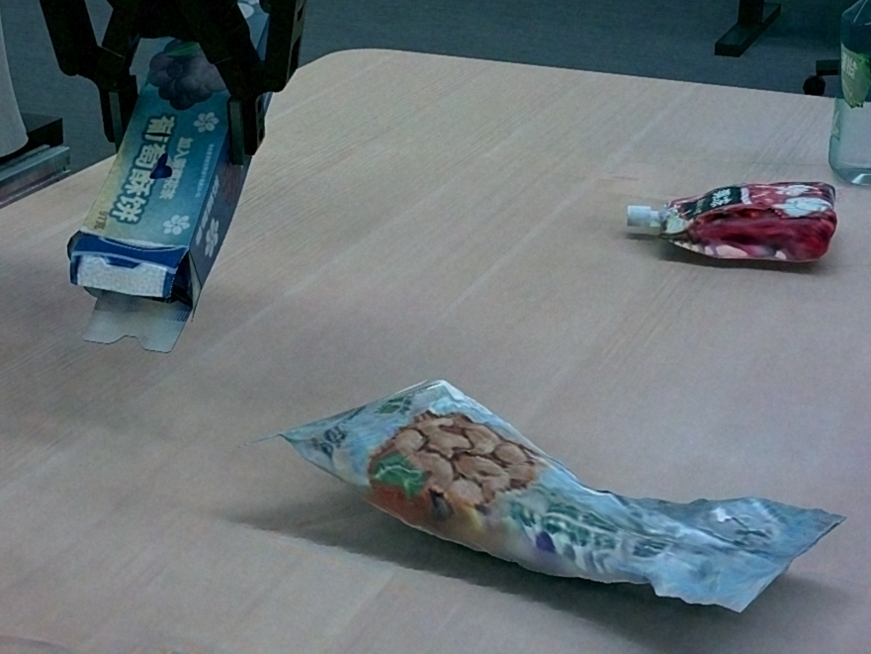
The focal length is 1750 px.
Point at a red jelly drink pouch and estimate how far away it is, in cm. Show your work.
Location: (803, 236)
Endpoints: (650, 222), (837, 222)
Size in pixels = 837 − 650 = 187 px
Real size ≈ 12.2 cm
Depth = focal length × real size / size in pixels = 1750 × 12.2 / 187 = 114.2 cm
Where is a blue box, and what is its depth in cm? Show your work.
Location: (206, 190)
Endpoints: (106, 177), (229, 226)
Size in pixels = √((229 − 106)² + (226 − 177)²) = 132 px
Real size ≈ 6.9 cm
Depth = focal length × real size / size in pixels = 1750 × 6.9 / 132 = 91.5 cm
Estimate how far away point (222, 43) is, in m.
0.853
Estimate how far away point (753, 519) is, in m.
0.724
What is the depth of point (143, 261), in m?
0.828
